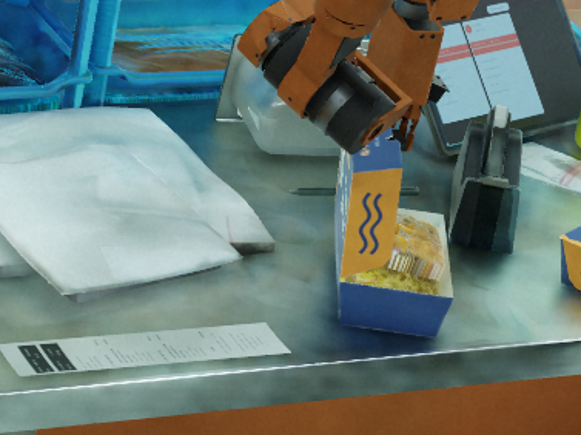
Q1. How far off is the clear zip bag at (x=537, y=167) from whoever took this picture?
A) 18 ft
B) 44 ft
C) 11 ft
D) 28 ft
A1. C)

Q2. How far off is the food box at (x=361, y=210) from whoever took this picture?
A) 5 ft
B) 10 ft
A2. B)

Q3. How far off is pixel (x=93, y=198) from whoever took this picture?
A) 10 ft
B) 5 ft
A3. A)

